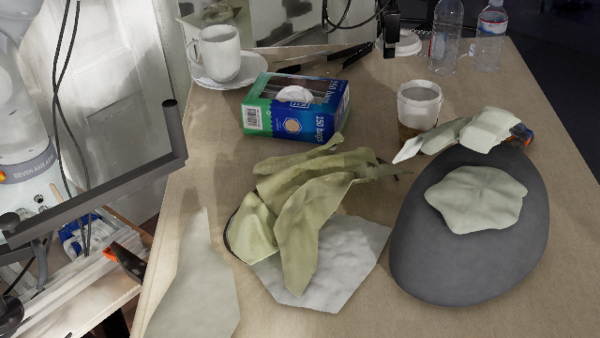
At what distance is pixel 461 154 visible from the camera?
3.054 feet

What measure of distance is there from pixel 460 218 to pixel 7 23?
816mm

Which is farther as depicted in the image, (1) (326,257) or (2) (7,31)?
(2) (7,31)

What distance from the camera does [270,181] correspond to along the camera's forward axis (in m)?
1.041

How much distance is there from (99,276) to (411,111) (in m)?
0.654

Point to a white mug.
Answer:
[219, 43]

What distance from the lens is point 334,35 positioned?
1.933 m

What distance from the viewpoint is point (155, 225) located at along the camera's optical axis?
94.03 inches

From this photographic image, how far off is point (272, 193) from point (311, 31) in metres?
0.904

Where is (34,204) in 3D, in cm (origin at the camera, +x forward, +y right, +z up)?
(117.0, -51.2, -6.8)

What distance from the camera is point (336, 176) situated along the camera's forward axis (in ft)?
3.398

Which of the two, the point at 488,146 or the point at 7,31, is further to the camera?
the point at 7,31

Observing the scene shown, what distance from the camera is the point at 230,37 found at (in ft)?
4.645

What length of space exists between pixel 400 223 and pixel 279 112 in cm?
41.2

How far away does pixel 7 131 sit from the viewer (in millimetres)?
1082

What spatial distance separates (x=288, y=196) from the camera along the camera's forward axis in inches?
40.18

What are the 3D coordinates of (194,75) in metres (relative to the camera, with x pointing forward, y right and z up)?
(1.422, -0.247, 0.219)

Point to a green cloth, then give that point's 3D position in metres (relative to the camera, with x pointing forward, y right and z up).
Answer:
(310, 183), at (1.010, 0.018, -0.024)
